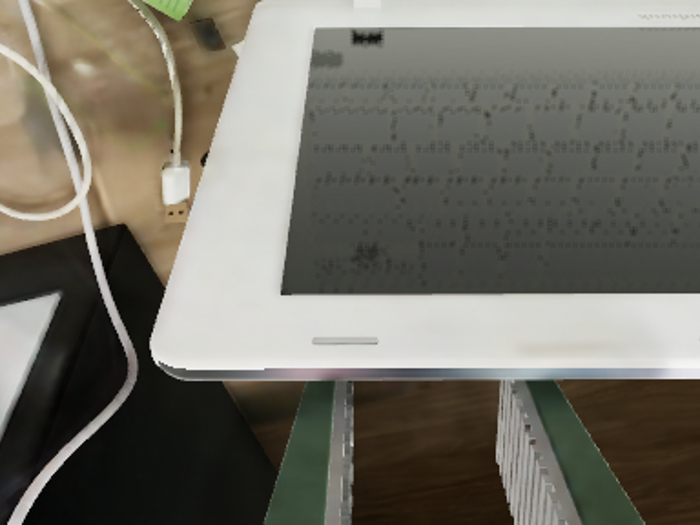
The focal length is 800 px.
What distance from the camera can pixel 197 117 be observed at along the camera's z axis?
1.149 feet

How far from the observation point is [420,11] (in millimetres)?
282

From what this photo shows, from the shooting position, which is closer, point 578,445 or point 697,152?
point 578,445

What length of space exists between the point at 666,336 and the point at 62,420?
0.759 ft

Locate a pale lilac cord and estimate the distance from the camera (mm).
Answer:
(124, 394), 306 mm

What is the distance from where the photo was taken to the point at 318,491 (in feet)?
0.377

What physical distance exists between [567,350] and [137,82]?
0.255 meters

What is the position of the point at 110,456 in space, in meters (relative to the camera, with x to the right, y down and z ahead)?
(-0.097, 0.079, 0.325)

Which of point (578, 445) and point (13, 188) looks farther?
point (13, 188)

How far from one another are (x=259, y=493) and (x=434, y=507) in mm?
130

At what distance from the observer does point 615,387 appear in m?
0.458

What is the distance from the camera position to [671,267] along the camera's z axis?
162mm

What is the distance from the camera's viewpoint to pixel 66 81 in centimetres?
34.0

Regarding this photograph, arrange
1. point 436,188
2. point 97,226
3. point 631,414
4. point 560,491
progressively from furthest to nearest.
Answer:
point 631,414, point 97,226, point 436,188, point 560,491

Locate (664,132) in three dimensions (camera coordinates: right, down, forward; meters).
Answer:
(0.083, -0.035, 0.209)

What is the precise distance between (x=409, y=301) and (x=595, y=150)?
7.9 centimetres

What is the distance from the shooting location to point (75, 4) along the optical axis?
12.56 inches

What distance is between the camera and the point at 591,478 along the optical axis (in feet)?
0.384
